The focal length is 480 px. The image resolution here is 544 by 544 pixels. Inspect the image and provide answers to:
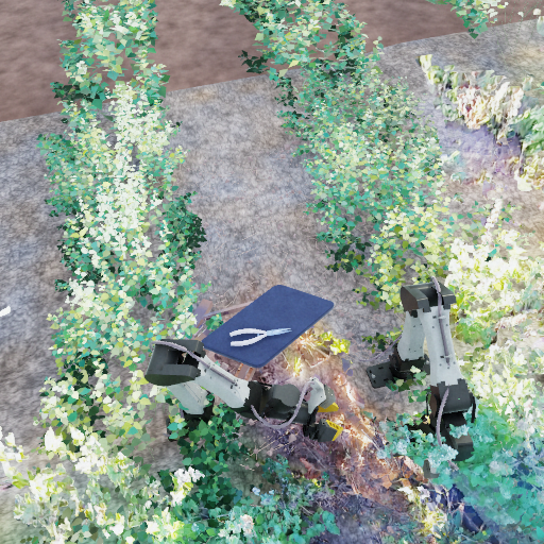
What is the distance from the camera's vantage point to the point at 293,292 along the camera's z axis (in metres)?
1.389

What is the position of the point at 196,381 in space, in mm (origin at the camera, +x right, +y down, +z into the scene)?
(-176, 254, 1107)

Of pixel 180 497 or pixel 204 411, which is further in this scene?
pixel 204 411

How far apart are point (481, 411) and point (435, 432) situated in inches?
4.68

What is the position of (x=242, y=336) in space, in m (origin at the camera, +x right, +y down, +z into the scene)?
(-0.080, 0.176, 1.309)

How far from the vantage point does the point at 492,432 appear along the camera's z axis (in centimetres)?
111.0

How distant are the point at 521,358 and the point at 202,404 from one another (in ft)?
2.637

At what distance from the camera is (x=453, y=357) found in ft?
3.565

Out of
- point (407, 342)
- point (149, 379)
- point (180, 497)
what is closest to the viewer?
point (180, 497)

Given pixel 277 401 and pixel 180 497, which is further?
pixel 277 401

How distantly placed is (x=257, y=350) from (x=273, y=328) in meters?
0.077

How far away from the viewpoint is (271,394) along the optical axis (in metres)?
1.157

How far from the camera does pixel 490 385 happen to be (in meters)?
1.142

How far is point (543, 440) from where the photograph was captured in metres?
1.200

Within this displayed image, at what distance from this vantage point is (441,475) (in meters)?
1.082

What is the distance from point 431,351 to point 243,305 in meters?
0.590

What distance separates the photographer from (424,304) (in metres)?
1.097
